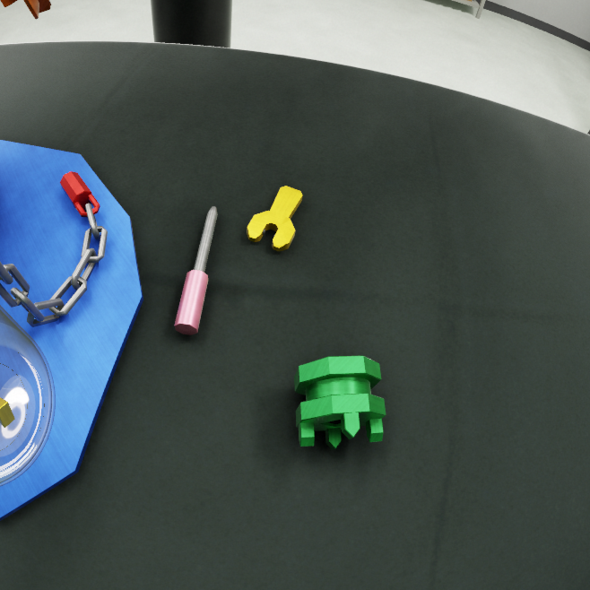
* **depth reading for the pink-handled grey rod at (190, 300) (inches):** 8
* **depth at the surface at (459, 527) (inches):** 6
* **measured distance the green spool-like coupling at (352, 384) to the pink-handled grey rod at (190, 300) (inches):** 3
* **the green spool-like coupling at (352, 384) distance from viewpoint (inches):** 6
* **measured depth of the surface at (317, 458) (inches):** 7
